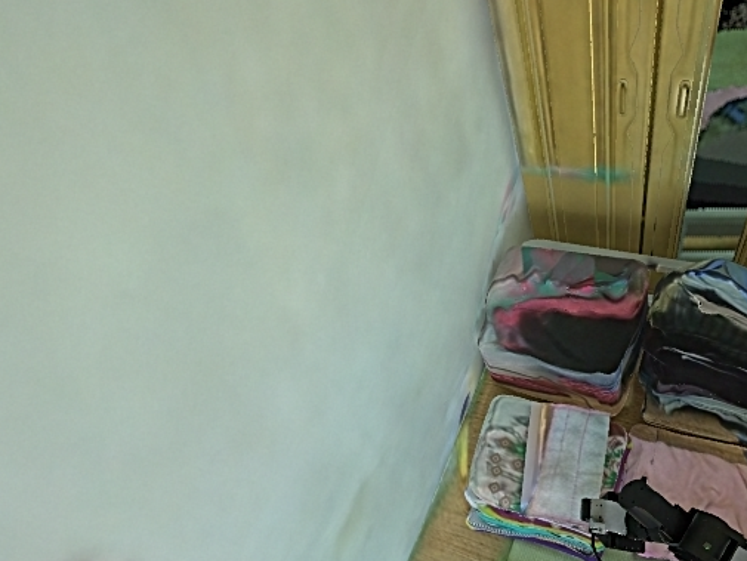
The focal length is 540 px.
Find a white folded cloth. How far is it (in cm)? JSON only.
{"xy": [559, 431], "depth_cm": 119.6}
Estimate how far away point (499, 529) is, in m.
1.260
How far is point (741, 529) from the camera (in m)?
1.159
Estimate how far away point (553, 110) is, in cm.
113.6
